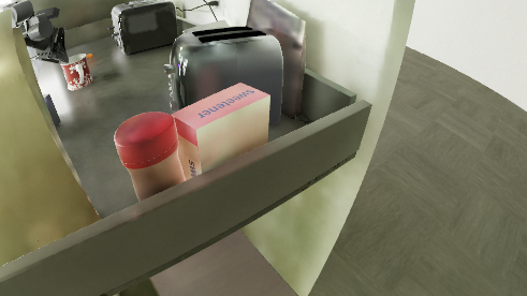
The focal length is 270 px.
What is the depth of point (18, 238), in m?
0.283
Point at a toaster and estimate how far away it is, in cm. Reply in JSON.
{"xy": [132, 35], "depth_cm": 90.8}
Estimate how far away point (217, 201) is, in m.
0.342
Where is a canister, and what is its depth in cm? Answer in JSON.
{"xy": [143, 157], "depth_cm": 27.4}
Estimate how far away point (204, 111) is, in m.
0.319
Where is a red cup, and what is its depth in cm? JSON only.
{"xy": [76, 78], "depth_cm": 72.9}
